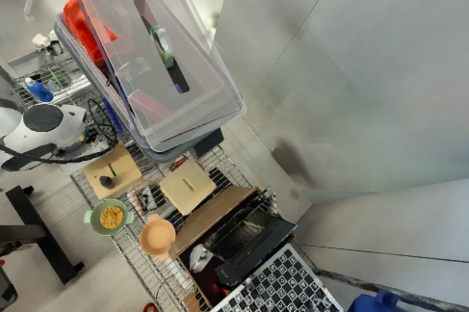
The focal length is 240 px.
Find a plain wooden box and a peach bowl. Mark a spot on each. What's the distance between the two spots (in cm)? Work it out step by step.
Plain wooden box: at (189, 180), depth ≈ 85.4 cm
Peach bowl: at (160, 237), depth ≈ 85.5 cm
Gap across the image ≈ 23.2 cm
Depth gap = 85.5 − 85.4 = 0.1 cm
Straight-line distance = √(gap across the image² + depth gap²) = √(23.2² + 0.1²) = 23.2 cm
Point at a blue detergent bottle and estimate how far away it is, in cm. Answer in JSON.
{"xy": [39, 93], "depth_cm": 87.7}
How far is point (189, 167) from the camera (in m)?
0.87
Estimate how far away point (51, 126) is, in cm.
52.0
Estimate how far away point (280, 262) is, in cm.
67.2
